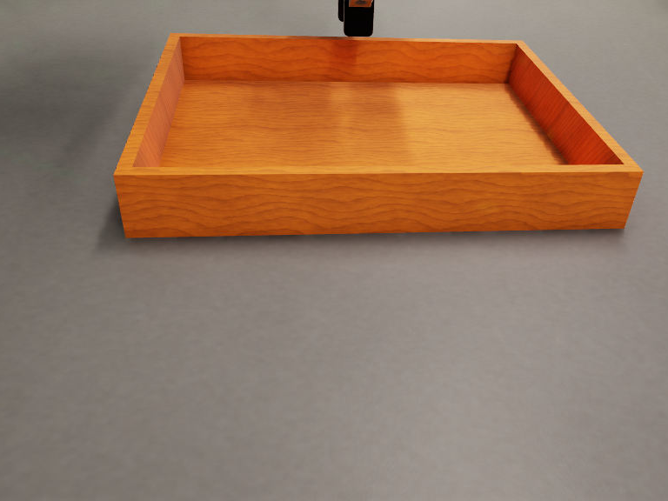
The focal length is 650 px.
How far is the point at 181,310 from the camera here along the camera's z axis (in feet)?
1.03

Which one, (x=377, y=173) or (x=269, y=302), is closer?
(x=269, y=302)

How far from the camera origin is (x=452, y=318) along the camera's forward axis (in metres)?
0.31

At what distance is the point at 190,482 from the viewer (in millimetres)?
238

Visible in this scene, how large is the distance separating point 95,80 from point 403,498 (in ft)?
1.43

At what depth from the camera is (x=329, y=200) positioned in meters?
0.35

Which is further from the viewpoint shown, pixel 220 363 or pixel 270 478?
pixel 220 363

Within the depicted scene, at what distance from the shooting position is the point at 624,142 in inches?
18.79

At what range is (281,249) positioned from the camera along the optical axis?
35.6 cm

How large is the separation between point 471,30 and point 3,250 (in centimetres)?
52.0

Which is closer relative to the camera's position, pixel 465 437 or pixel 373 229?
pixel 465 437

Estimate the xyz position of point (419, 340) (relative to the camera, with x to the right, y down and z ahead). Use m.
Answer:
(0.040, 0.042, 0.300)

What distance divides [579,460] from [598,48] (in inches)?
20.85

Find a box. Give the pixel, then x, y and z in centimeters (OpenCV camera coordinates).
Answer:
(210,116), at (-8.9, -9.8, 47.9)

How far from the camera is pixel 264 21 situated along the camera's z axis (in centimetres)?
68.1

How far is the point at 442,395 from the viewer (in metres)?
0.27

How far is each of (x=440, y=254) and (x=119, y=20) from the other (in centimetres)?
47.2

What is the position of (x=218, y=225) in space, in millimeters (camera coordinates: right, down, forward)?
(-62, -13, 359)
